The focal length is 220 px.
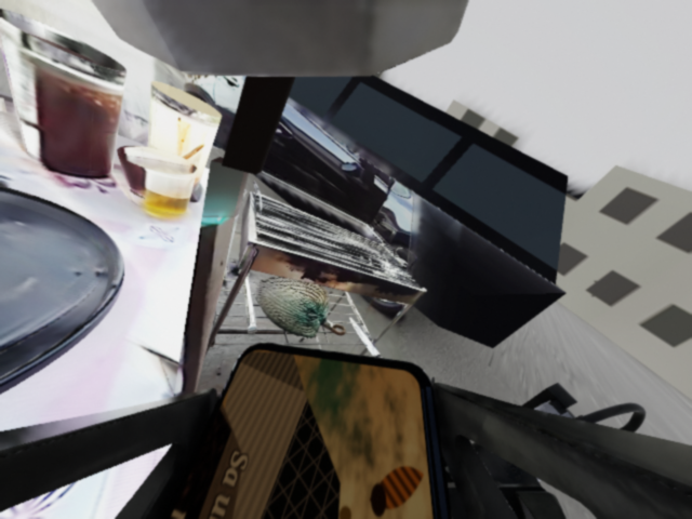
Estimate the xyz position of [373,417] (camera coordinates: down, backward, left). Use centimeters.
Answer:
(5.0, -7.1, -0.9)

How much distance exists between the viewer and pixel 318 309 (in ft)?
2.621

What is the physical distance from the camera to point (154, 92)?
0.332 metres

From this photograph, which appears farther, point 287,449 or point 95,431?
point 287,449

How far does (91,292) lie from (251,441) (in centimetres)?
25.2

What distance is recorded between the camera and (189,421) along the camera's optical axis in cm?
6.7

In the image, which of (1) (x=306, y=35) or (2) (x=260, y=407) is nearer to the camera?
(1) (x=306, y=35)

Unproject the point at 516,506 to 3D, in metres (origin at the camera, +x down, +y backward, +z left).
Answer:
(0.145, -0.132, -0.100)

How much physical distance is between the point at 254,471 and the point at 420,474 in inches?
1.79

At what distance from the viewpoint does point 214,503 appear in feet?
0.187

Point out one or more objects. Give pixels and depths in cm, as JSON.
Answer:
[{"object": "green woven fan", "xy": [279, 296], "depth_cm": 76.1}, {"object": "brown drink glass", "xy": [87, 105], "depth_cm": 28.6}, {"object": "plastic cup", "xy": [161, 184], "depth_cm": 31.8}]

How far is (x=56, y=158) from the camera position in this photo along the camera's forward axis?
0.307 metres

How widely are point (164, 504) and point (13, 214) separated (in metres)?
0.352

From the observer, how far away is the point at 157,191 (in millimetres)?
324

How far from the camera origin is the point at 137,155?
0.330 meters

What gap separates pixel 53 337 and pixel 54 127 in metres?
0.296

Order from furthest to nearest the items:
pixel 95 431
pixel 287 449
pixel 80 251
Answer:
pixel 80 251
pixel 287 449
pixel 95 431

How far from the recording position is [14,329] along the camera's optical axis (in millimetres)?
164
